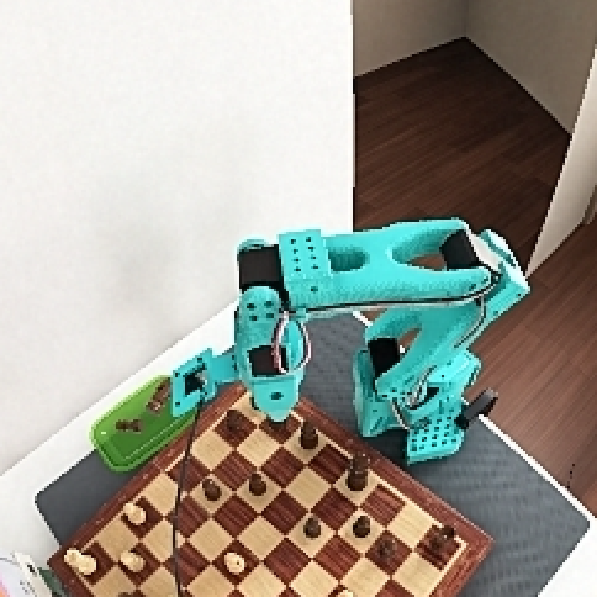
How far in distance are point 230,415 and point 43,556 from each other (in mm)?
237

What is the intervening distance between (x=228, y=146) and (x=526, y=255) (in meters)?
1.46

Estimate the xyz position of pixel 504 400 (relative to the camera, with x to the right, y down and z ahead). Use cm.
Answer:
(55.9, 25.7, 133.9)

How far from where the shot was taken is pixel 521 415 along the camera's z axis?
4.291 feet

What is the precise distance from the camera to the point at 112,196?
16.50 inches

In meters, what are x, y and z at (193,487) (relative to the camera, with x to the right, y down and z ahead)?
(-0.093, 0.168, 0.445)

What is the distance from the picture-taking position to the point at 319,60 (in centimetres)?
49.7

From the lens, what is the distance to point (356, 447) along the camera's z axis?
467 millimetres

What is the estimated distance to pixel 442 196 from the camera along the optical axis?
6.188 ft

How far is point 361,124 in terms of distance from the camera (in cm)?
222.0

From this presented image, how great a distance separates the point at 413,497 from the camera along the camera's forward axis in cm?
43.4

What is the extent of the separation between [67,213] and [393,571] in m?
0.40

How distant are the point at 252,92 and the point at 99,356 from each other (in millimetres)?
299

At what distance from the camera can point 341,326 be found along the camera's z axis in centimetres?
58.9

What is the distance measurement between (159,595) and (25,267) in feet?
0.97

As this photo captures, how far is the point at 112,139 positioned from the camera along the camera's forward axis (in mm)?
389

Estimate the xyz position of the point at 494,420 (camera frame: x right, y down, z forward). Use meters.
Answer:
(0.520, 0.302, 1.303)

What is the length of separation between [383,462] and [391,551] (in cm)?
9.0
